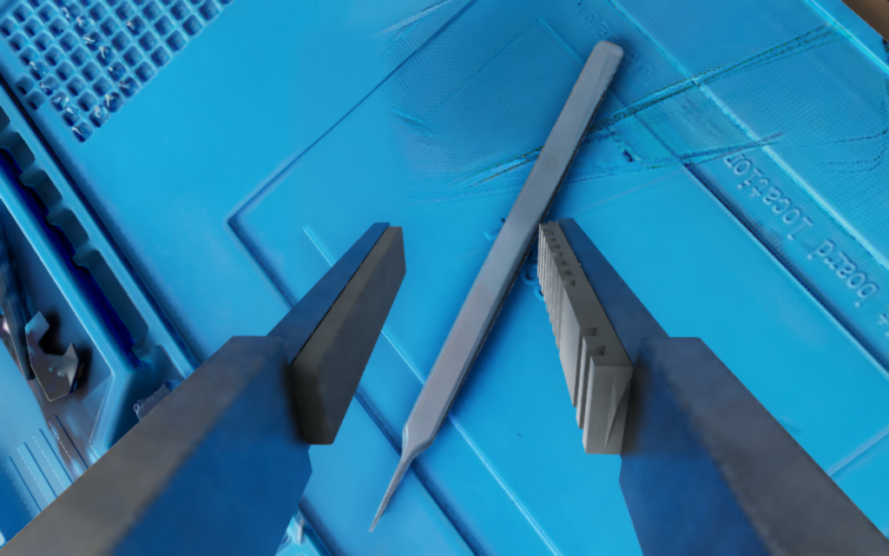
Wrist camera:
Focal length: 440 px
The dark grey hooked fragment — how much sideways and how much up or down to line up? left by 13.3 cm; down by 5.3 cm
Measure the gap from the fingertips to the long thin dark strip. 16.1 cm
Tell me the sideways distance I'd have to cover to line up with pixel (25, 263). left by 15.7 cm
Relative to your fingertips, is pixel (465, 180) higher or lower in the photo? higher
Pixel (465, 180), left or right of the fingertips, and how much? left by 0.3 cm
